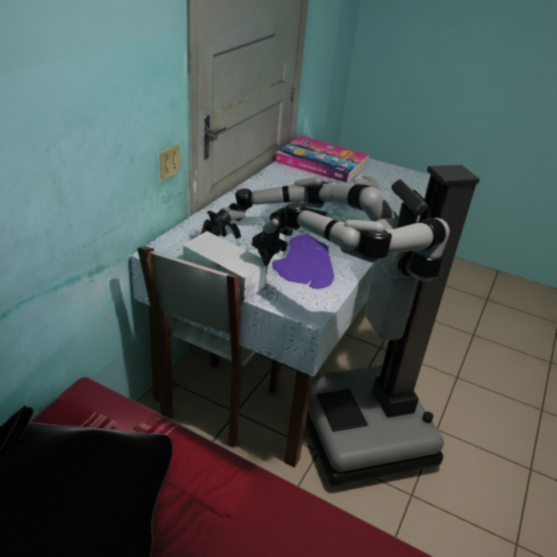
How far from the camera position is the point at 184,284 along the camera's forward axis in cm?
195.4

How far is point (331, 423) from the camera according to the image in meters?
2.257

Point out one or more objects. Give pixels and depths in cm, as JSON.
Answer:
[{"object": "purple cloth", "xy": [311, 264], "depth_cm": 213.4}, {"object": "wooden chair", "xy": [177, 289], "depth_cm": 198.6}, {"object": "double light switch", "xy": [170, 161], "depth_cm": 214.3}, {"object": "colorful box", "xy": [311, 157], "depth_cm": 287.2}]

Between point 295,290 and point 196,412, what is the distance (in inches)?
33.24

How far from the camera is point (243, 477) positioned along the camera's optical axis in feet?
5.969

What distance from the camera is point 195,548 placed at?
1.613m

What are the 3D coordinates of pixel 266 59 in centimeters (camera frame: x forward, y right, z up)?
(256.4, -5.2, 97.5)

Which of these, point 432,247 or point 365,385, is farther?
point 365,385

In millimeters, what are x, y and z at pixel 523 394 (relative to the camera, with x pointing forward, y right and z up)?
(2764, 1176, -558)

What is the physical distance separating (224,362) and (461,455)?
113.9 cm

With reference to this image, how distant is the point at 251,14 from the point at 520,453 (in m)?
2.148

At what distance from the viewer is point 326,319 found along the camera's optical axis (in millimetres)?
1881

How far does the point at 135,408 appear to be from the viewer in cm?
199.7

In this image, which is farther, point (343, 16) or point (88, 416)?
point (343, 16)

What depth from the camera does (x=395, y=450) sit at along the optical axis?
219.8cm

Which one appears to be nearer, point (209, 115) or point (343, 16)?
point (209, 115)

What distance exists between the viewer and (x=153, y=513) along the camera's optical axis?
1622 mm

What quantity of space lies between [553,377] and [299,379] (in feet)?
5.102
